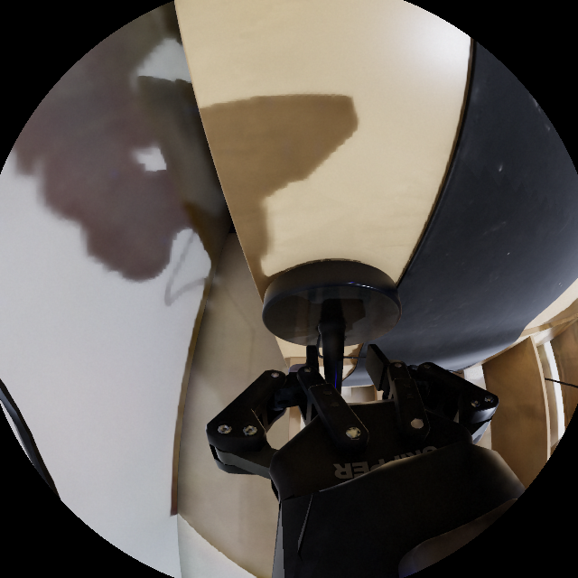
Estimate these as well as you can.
depth of the point at (63, 336)
No need to be exact. 20 centimetres
depth of the point at (307, 131)
No need to be exact. 8 centimetres
depth of the point at (131, 135)
No need to be exact. 30 centimetres
